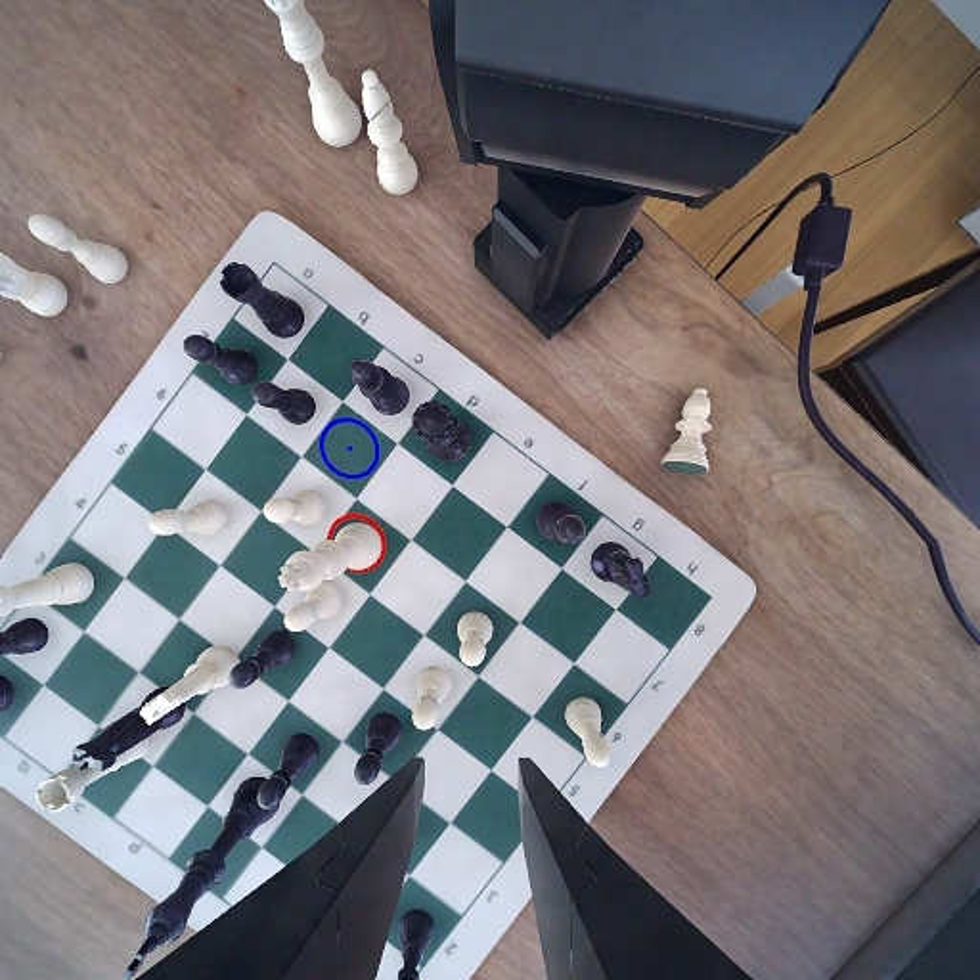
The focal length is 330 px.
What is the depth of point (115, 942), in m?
0.19
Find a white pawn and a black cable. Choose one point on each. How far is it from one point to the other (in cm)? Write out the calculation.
White pawn: pixel (427, 705), depth ~ 16.0 cm
Black cable: pixel (936, 565), depth ~ 17.2 cm
Difference across the image ~ 27.2 cm
Depth difference = 17.2 - 16.0 = 1.2 cm
Total distance = sqrt(difference across the image**2 + depth difference**2) = sqrt(27.2**2 + 1.2**2) = 27.2 cm
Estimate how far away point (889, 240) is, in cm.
91.5
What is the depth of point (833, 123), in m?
0.91
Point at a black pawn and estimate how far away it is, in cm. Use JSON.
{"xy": [284, 645], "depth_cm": 18.1}
